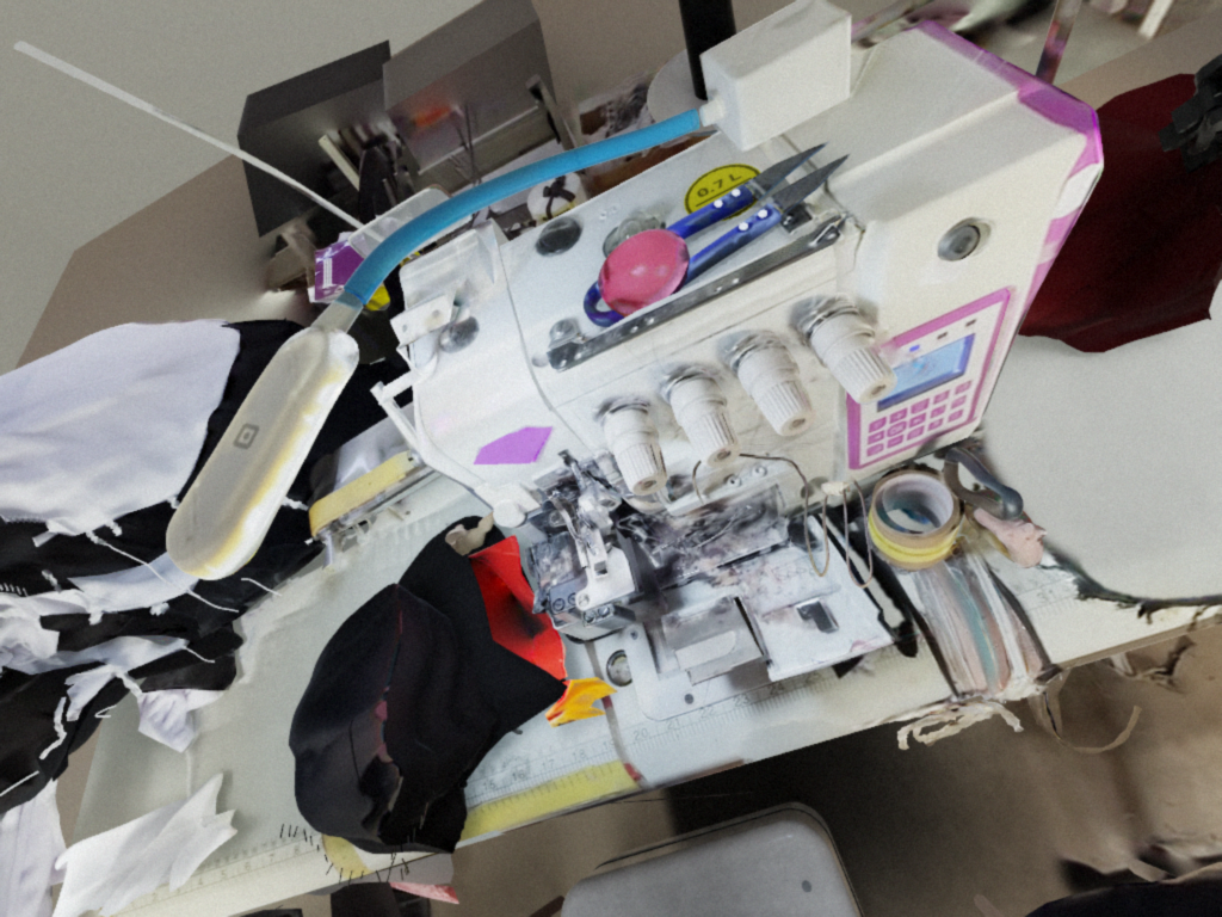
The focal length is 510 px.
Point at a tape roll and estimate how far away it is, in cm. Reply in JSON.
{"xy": [900, 548], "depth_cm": 32.7}
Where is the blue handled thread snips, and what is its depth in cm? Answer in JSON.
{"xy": [618, 283], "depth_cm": 20.5}
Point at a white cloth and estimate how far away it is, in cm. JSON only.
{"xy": [134, 866], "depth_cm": 41.0}
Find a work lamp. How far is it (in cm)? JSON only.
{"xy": [288, 386], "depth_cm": 15.2}
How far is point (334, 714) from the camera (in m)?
0.329
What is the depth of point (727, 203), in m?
0.206
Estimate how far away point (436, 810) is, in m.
0.363
